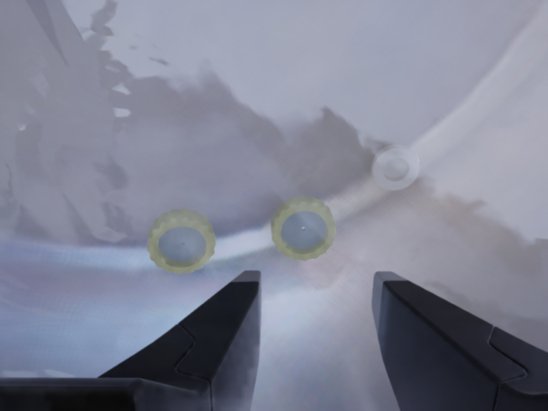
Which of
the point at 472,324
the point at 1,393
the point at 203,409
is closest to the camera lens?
the point at 1,393

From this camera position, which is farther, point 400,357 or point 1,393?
point 400,357

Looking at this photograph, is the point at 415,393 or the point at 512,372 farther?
the point at 415,393

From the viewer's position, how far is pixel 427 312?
0.260 ft

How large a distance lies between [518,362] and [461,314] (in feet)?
0.06

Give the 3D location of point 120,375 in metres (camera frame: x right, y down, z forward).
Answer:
(-0.020, 0.022, 0.057)

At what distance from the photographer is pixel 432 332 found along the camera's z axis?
0.242 ft

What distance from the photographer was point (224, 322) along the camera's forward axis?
7.4cm

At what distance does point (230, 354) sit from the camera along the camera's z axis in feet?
0.22

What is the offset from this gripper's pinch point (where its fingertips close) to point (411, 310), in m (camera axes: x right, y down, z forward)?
(0.015, -0.002, -0.027)

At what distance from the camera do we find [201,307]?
0.08 meters

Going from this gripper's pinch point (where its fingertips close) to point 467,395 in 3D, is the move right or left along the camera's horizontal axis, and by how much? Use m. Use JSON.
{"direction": "right", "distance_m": 0.018}

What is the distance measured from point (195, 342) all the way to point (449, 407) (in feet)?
0.14

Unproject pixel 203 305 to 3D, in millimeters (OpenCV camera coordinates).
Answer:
(-13, 19, 82)

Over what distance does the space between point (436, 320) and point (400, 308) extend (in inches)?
0.43

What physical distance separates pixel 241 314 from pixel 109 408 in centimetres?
4.5

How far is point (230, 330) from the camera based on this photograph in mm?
71

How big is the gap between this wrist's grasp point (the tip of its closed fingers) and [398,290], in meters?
0.02

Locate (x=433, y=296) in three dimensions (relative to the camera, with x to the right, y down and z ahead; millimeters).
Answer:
(32, 18, 88)

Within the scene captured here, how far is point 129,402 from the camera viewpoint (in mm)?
34

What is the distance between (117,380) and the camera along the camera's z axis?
0.115ft

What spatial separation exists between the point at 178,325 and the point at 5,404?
40mm

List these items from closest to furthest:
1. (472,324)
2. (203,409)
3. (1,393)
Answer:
(1,393)
(203,409)
(472,324)

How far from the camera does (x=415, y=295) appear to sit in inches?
3.47

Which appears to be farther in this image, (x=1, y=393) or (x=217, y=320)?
(x=217, y=320)
